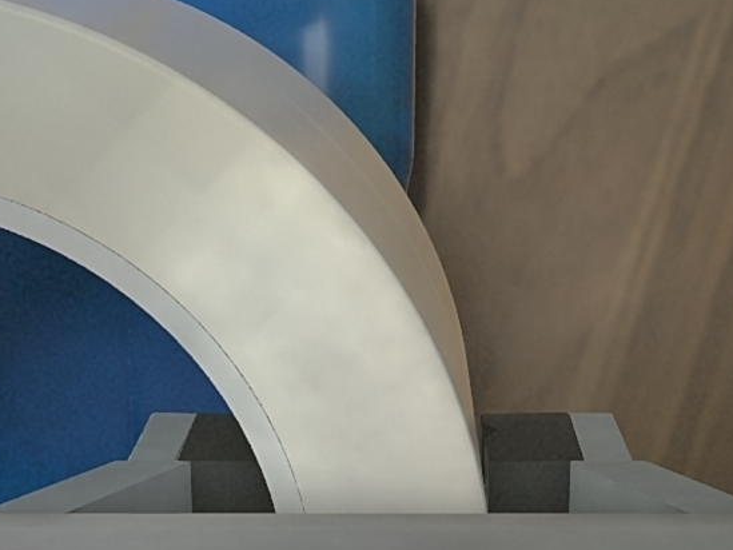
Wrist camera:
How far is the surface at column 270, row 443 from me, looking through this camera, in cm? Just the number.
13.2

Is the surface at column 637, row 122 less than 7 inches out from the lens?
No.

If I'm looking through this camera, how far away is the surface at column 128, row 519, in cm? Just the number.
10.7

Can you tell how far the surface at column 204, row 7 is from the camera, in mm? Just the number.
208

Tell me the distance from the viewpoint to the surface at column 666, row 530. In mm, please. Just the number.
102

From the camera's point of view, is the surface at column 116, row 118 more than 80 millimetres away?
Yes.

